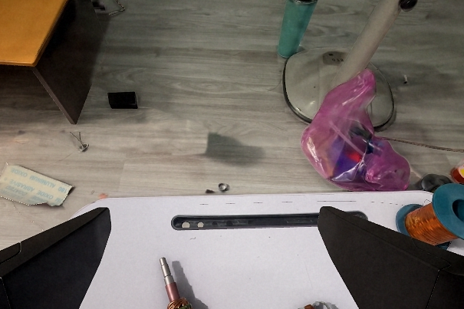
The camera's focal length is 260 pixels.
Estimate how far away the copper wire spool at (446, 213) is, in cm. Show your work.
Physical size ≈ 7.1 cm
Opposite edges: (441, 185), (451, 240)
Size in pixels = √((451 − 441)² + (240 − 185)²) = 56 px
Depth = focal length × physical size ÷ size in pixels = 260 × 7.1 ÷ 56 = 33.0 cm
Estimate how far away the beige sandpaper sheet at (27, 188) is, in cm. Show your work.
Physical size ≈ 8.7 cm
Opposite edges: (23, 203), (33, 171)
Size in pixels = √((33 − 23)² + (203 − 171)²) = 34 px
Depth = focal length × physical size ÷ size in pixels = 260 × 8.7 ÷ 34 = 66.5 cm
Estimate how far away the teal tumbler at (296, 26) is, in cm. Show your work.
Physical size ≈ 8.2 cm
Opposite edges: (282, 20), (305, 30)
Size in pixels = √((305 − 282)² + (30 − 20)²) = 25 px
Depth = focal length × physical size ÷ size in pixels = 260 × 8.2 ÷ 25 = 85.3 cm
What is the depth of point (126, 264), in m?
0.349
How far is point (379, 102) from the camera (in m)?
0.792
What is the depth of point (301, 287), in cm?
34.3
